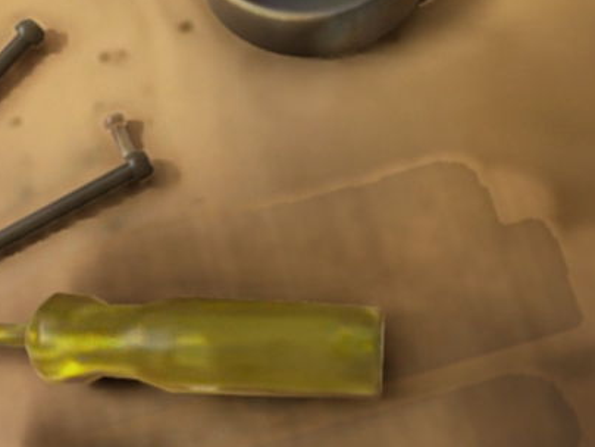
1. Work out how far point [494, 93] is from the dark metal pin at pixel [72, 203]. Roughly is fine.
0.09 metres
2. Work out how far the yellow handled screwdriver at pixel [285, 356] is from the long dark screw at pixel [18, 46]. Roughly is fine.
0.10 metres
3. Work out how far point [501, 72] is from the short screw at pixel [115, 125]. Roughly is fine.
0.09 metres
4. Work out how far point [426, 80] is from point [34, 3]. Roughly is fine.
0.10 metres
5. Work out how far point [94, 280] is from point [423, 196]. Roughly is fine.
0.07 metres
6. Does the camera see the long dark screw at pixel [18, 46] from a shorter distance than point [378, 443]? Answer yes or no.
no
